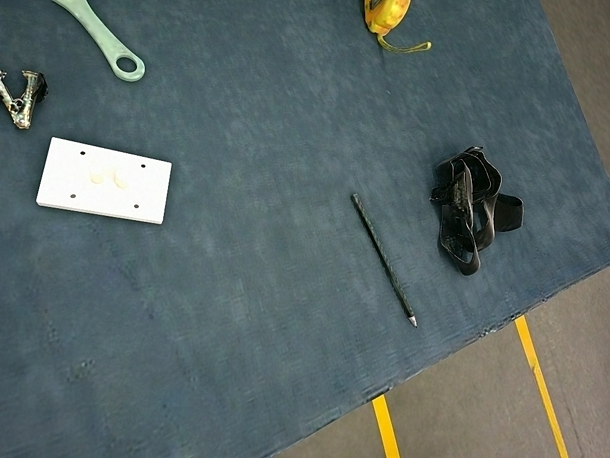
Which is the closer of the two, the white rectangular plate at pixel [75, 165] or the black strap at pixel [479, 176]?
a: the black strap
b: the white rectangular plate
b
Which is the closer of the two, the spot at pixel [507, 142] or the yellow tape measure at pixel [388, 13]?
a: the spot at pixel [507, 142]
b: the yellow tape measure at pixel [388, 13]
b
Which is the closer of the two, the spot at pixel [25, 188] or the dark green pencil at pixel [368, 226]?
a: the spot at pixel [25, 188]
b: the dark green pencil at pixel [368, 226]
a
